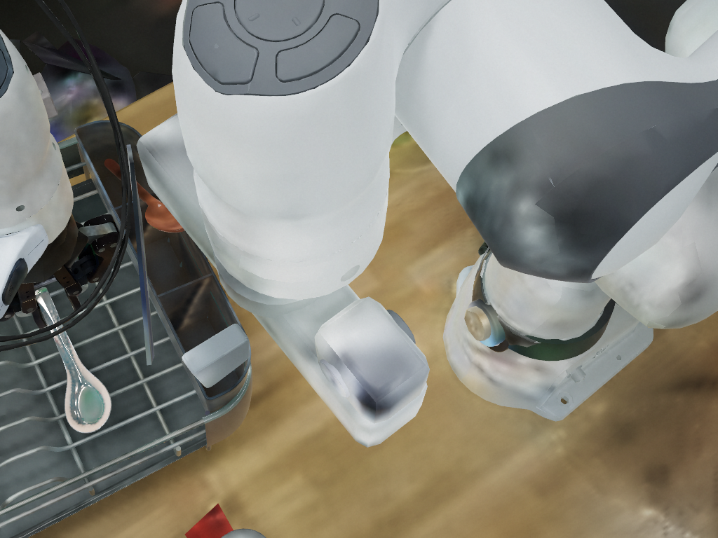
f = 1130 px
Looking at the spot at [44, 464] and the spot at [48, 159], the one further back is the spot at [44, 464].
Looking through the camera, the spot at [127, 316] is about 111.2 cm away.
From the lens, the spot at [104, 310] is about 111.3 cm away.
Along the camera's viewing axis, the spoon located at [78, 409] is 104.4 cm out.
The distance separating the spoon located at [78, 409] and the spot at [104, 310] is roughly 11.3 cm.
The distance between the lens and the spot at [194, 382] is 100.3 cm.
